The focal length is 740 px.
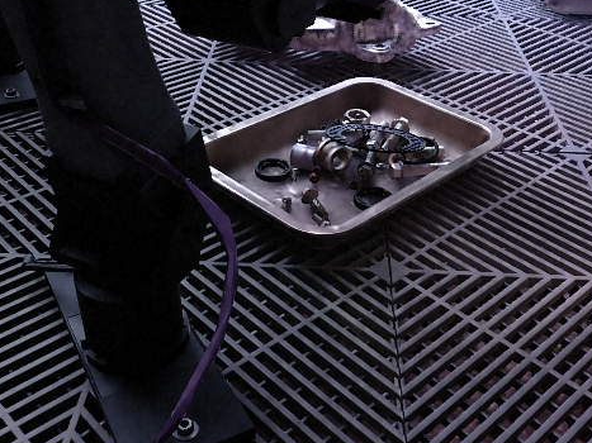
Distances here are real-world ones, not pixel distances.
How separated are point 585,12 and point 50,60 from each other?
0.926m

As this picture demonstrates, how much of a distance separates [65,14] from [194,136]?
114mm

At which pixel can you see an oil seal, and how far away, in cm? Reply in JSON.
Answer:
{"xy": [378, 193], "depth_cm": 65.0}

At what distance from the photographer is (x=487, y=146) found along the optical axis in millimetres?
667

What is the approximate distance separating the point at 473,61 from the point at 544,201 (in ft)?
1.057

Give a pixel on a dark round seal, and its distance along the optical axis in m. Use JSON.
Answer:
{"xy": [261, 163], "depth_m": 0.687}

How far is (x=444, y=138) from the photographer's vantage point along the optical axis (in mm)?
732

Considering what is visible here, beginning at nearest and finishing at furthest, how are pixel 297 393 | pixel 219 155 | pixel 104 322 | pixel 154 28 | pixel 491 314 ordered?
1. pixel 104 322
2. pixel 297 393
3. pixel 491 314
4. pixel 219 155
5. pixel 154 28

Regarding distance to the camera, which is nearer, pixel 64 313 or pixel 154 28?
pixel 64 313

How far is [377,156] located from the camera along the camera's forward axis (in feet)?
2.313

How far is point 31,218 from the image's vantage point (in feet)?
2.096

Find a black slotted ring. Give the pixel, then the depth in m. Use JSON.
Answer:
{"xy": [413, 139], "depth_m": 0.697}

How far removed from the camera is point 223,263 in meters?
0.575

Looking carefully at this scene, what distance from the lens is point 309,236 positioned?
21.72 inches

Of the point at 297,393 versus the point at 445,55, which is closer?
the point at 297,393

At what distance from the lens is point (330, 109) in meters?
0.759

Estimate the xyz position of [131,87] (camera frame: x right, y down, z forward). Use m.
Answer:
(-0.083, -0.068, 0.376)

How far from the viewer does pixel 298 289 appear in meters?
0.557

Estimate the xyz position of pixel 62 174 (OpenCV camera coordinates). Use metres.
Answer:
(-0.128, -0.026, 0.412)

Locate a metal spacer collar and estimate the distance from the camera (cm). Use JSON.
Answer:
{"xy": [330, 160], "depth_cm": 66.3}

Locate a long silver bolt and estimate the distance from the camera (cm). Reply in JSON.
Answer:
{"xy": [413, 170], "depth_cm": 67.0}
